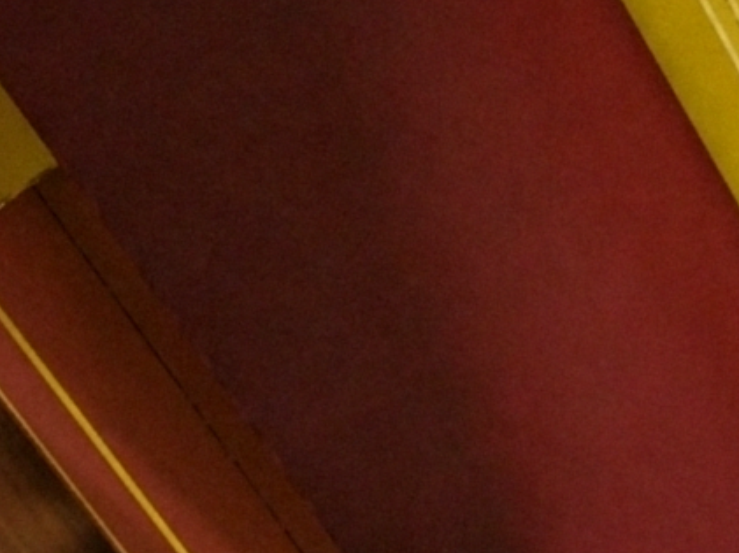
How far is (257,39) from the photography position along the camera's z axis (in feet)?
0.301

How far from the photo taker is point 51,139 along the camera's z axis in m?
0.084

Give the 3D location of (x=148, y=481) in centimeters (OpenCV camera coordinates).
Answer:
(-2.3, 2.1, 12.5)

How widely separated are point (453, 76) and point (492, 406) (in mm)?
26

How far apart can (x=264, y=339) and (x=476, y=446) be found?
2.0 cm

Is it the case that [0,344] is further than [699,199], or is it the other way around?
[0,344]

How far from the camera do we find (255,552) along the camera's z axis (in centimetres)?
11.0

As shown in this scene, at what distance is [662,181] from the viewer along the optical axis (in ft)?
0.356

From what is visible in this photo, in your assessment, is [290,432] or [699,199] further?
[699,199]

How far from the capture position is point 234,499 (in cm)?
10.4

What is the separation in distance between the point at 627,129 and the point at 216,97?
0.037 m

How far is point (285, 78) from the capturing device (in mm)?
93

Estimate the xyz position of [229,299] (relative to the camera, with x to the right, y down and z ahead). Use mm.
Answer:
(-10, 2, 89)

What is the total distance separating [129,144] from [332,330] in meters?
0.020

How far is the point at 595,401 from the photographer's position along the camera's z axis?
0.103 metres

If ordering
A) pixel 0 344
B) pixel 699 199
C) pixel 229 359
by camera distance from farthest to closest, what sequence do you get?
1. pixel 0 344
2. pixel 699 199
3. pixel 229 359

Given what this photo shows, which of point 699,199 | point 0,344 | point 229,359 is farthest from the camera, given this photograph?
point 0,344

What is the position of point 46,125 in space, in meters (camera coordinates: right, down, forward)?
(-0.022, -0.010, 0.084)

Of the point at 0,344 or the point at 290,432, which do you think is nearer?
the point at 290,432

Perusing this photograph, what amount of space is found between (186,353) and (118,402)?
2.7 cm

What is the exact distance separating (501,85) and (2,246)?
0.150 feet

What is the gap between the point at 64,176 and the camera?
85 millimetres

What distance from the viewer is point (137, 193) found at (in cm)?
8.6
